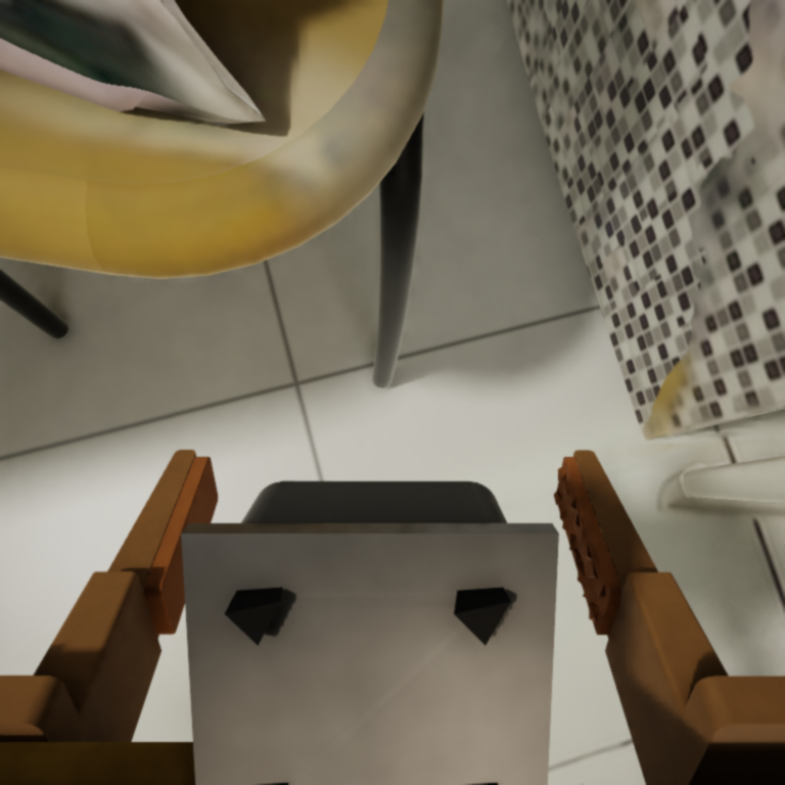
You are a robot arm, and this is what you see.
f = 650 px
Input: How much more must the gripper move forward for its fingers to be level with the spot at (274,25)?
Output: Roughly 159 millimetres.
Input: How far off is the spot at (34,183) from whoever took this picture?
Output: Roughly 216 millimetres.
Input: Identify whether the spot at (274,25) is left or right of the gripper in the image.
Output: Left.
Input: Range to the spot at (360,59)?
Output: Roughly 231 millimetres.
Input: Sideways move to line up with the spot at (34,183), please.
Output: 117 millimetres left.
